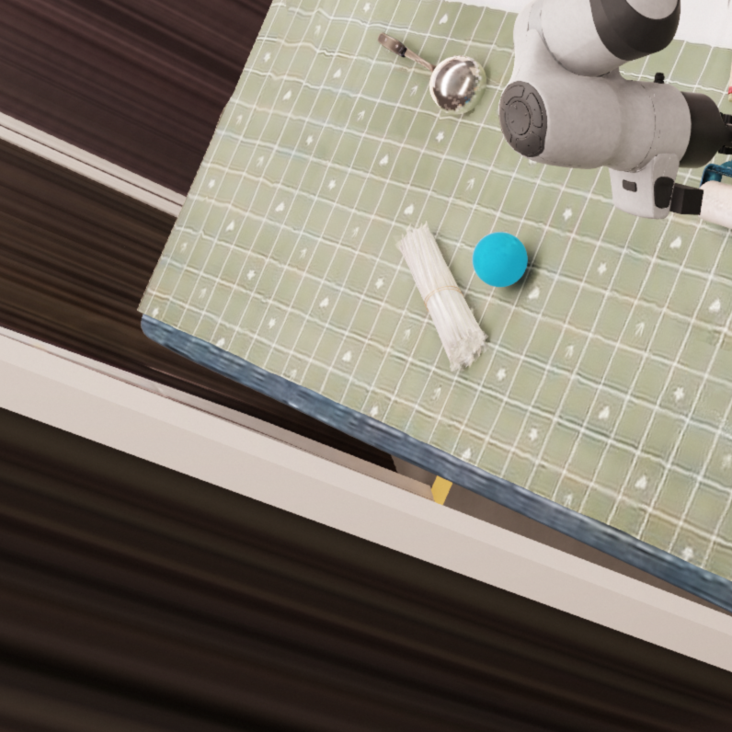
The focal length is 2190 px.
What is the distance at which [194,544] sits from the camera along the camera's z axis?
1.46m

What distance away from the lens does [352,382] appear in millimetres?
2710

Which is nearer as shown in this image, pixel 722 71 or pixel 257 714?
pixel 257 714

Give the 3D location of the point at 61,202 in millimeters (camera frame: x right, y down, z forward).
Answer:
(-478, -256, 3447)

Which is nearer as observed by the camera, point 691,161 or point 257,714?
point 257,714

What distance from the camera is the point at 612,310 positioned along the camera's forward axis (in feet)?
7.83

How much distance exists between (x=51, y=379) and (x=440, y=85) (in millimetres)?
1520

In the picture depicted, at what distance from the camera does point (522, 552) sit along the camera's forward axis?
1463mm

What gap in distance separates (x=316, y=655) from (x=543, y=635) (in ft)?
0.56

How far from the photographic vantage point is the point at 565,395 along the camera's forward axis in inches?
94.43

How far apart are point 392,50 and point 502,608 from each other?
4.654 feet

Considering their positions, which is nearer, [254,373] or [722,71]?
[722,71]

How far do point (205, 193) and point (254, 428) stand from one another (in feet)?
1.31

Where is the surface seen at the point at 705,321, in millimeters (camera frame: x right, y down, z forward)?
(353, -46, 2269)

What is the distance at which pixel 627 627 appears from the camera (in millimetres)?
1547

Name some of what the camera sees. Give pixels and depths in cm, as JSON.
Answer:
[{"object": "ladle", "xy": [451, 77], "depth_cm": 269.0}]

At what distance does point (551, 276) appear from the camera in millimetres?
2485

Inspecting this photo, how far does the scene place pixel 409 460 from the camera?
258.1 centimetres
